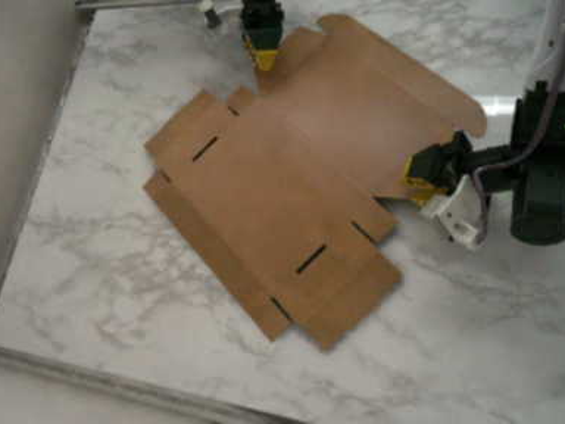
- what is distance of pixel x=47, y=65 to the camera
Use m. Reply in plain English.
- It's 1.101 metres away.
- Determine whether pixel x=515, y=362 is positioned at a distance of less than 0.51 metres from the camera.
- Nope
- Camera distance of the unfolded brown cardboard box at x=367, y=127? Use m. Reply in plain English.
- The unfolded brown cardboard box at x=367, y=127 sits about 0.836 metres away.
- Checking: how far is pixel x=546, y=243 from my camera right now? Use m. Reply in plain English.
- The camera is 0.608 metres from pixel x=546, y=243.
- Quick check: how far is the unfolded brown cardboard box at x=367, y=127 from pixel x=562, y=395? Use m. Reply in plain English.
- Estimated: 0.440 metres.
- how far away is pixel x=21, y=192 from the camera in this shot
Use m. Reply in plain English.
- It's 1.065 metres away.
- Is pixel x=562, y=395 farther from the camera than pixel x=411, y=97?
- Nope
